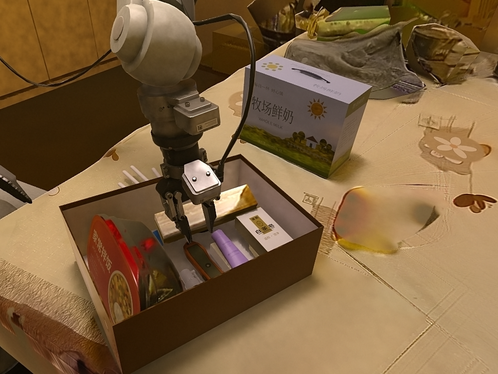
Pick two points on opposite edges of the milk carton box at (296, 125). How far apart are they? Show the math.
Physical span: about 23.3 cm
Endpoints: (285, 159), (316, 68)
Apparent span = sqrt((316 - 285)^2 + (159 - 68)^2) = 96 px
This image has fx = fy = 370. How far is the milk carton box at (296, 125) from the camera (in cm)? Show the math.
Depth = focal length * physical span / apparent span = 370 * 23.3 / 96 = 89.8 cm
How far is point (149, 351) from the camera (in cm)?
49.2
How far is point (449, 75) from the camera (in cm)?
141.4
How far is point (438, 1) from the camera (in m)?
1.604
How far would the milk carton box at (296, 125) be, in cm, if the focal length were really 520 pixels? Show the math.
Depth = focal length * physical span / apparent span = 520 * 23.3 / 96 = 126.2 cm
